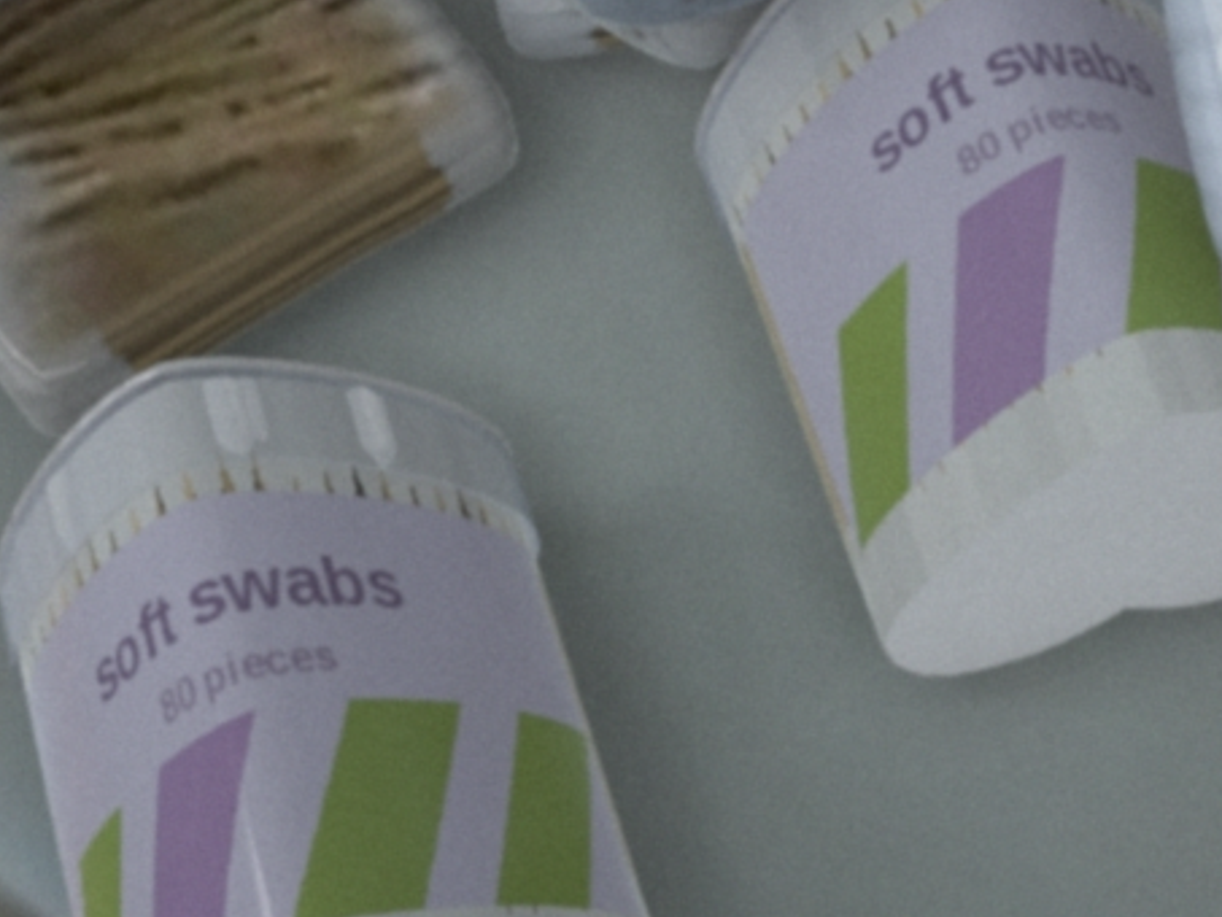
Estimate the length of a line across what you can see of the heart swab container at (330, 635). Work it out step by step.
Actual size: about 5.8 cm
Opposite edges: (67, 883), (585, 720)
Apparent size = sqrt((585 - 67)^2 + (883 - 720)^2) = 543 px
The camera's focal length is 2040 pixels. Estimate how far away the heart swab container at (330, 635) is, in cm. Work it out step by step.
Distance from the camera = focal length * actual size / apparent size = 2040 * 5.8 / 543 = 21.8 cm
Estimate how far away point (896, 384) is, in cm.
22.6
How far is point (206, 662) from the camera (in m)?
0.202
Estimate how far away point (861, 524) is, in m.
0.234
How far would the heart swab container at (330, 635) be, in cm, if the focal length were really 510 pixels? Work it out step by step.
Distance from the camera = focal length * actual size / apparent size = 510 * 5.8 / 543 = 5.4 cm
